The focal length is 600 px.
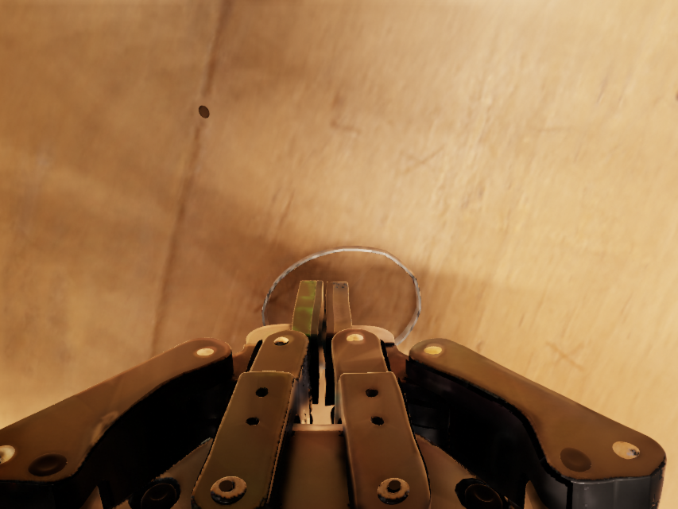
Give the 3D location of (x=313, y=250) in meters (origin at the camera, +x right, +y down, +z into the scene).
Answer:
(-0.008, -0.001, 0.199)

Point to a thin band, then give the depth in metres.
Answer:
(264, 311), 0.201 metres

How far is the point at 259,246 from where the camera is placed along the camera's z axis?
199 millimetres

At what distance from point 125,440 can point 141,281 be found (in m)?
0.094

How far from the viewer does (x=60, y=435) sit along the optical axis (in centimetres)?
11.0

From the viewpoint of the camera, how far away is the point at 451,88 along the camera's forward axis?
18.1 cm

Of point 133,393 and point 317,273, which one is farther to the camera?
point 317,273

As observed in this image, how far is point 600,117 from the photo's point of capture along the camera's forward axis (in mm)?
183

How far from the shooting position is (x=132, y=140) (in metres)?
0.188

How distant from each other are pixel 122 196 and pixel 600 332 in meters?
0.167

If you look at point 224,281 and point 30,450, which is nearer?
point 30,450

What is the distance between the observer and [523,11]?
17.4 centimetres

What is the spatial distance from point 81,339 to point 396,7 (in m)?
0.153

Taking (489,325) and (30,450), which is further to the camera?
(489,325)

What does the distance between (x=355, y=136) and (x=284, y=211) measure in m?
0.034

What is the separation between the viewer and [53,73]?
182 millimetres

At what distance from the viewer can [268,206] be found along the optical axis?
194 mm

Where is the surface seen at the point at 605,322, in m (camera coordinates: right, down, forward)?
(0.091, 0.023, 0.205)
